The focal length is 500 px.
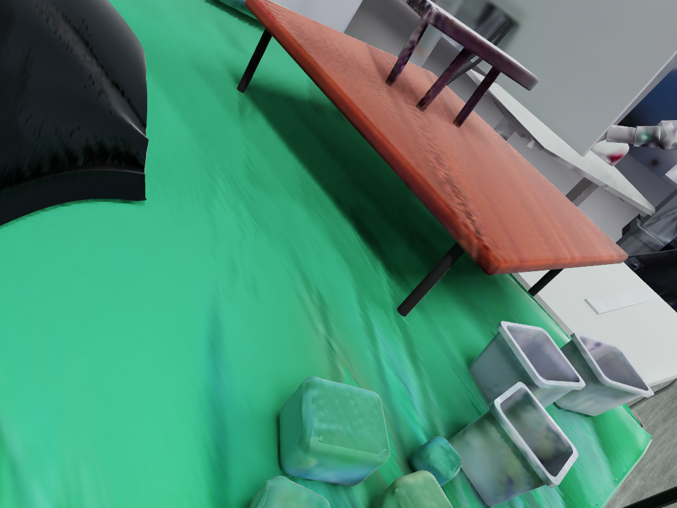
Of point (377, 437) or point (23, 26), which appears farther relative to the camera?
point (23, 26)

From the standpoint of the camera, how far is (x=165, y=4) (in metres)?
0.553

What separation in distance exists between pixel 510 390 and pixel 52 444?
0.741 feet

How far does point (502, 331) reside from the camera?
1.101ft

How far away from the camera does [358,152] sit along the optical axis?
1.843 feet

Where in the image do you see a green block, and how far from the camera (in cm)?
(340,435), 21.0 cm

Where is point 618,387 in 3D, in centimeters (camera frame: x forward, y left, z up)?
(37.2, -20.3, -9.7)

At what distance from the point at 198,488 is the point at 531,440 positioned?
19.5 cm

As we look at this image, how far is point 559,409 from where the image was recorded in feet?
1.305

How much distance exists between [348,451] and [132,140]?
21.3cm

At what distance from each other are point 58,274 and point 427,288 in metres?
0.229

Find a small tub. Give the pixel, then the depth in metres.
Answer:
(503, 461), 0.266 metres

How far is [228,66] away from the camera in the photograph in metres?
0.527

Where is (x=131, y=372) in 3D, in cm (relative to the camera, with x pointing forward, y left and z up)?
(21.4, 8.9, -5.1)

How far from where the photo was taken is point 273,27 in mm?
422

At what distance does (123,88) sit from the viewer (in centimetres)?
33.8

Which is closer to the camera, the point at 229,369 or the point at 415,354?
the point at 229,369

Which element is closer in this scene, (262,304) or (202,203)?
(262,304)

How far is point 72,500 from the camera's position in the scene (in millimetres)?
168
